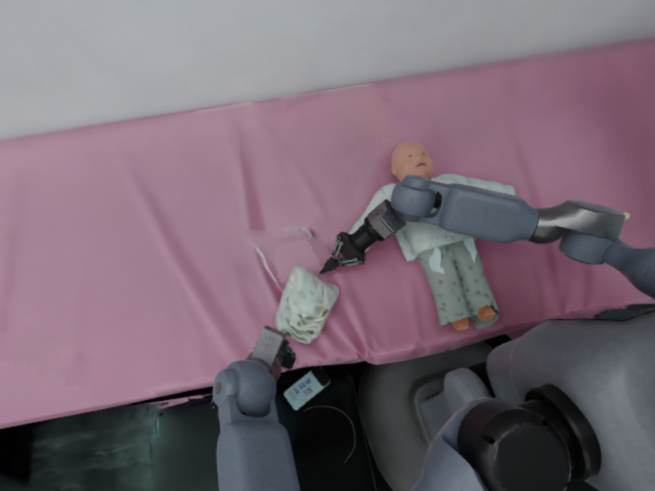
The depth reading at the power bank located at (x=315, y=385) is 1.238 m.
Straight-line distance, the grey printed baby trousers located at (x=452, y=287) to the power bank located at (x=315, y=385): 0.548 m.
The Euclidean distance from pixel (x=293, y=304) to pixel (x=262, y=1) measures 0.707 m.
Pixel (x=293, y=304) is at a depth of 0.958 m.
